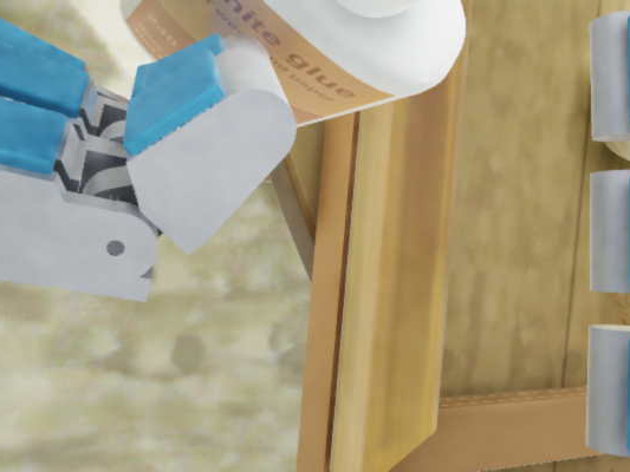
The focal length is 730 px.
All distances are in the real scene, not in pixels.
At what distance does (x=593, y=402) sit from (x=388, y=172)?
0.166 m

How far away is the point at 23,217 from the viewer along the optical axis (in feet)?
0.384

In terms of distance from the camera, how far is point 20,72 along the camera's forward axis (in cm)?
14.7

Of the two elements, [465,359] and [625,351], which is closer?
[625,351]

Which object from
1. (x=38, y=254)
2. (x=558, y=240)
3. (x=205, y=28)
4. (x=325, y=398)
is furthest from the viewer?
(x=558, y=240)

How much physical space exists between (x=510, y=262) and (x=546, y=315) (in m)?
0.042

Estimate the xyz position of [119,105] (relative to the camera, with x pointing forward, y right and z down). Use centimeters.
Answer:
(16.7, -4.4, -3.0)

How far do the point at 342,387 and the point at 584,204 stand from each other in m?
0.207

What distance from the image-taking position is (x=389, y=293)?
0.298 metres

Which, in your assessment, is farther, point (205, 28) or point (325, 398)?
point (325, 398)

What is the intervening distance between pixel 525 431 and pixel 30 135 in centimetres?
32.6

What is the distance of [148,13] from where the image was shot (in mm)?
207

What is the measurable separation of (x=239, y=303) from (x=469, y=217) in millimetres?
798

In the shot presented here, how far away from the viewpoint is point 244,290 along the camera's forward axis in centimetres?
115.9

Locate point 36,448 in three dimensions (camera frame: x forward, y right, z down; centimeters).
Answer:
(102.6, -38.9, 29.8)

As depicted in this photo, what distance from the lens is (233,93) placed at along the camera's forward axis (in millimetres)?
114

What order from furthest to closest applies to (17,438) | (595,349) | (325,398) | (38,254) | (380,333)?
(17,438) → (325,398) → (380,333) → (595,349) → (38,254)

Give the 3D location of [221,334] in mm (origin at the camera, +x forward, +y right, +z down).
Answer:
(1144, -146, 155)

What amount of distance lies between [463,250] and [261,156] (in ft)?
0.942

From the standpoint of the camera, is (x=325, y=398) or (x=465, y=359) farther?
(x=465, y=359)

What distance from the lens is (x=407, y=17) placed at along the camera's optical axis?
15.8 centimetres

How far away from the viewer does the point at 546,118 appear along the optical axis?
0.417m

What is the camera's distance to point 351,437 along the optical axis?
306 mm
